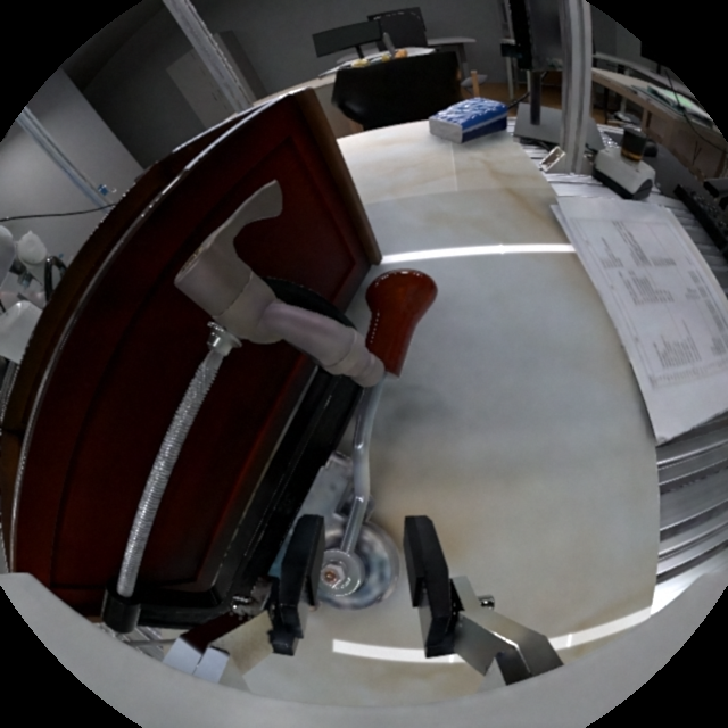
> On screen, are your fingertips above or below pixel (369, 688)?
Above.
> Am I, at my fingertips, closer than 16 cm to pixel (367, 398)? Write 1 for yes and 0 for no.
1
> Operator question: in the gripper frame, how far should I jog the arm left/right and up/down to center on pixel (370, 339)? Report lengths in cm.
Right by 0.2 cm / up by 8.8 cm.
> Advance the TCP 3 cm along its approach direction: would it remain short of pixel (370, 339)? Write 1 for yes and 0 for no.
1
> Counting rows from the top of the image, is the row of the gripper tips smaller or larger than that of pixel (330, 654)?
Smaller.
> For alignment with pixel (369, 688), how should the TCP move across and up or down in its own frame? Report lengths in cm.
Right by 0.2 cm / down by 19.5 cm.
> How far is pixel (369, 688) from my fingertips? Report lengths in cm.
Roughly 19.6 cm.
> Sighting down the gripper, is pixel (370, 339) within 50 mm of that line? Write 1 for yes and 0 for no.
0
